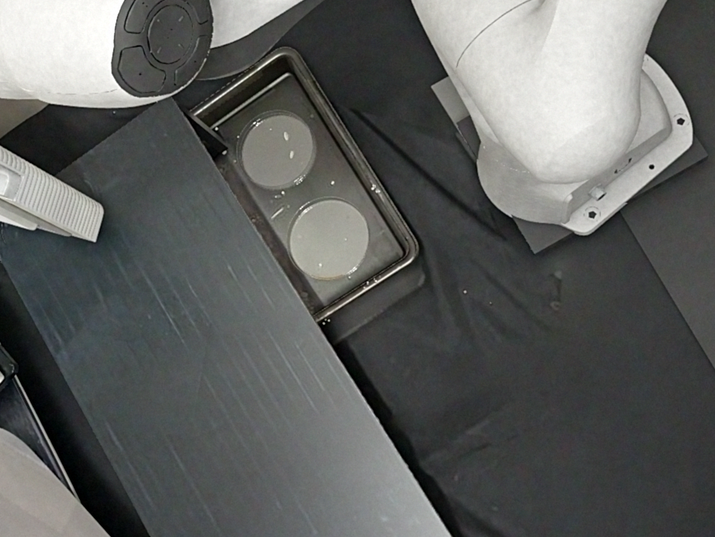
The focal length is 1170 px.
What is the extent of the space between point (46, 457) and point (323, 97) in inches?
19.31

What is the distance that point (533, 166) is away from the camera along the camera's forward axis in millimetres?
897

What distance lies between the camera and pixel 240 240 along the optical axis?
46.00 inches

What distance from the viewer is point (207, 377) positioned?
1.15 metres

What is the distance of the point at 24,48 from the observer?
622 millimetres

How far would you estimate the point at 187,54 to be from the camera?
2.071ft

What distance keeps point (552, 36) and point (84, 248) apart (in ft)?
1.88

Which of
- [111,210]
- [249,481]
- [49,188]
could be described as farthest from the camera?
[111,210]

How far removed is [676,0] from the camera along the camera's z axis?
4.198 feet

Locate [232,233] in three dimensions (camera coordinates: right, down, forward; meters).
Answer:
(-0.126, -0.035, 1.172)

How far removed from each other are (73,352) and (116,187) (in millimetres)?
177

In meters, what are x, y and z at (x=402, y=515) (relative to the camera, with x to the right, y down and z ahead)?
(0.041, 0.228, 1.082)

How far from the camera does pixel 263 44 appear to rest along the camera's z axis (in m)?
0.74

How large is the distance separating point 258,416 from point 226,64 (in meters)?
0.48

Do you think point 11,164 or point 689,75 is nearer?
point 11,164

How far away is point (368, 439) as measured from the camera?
43.40 inches
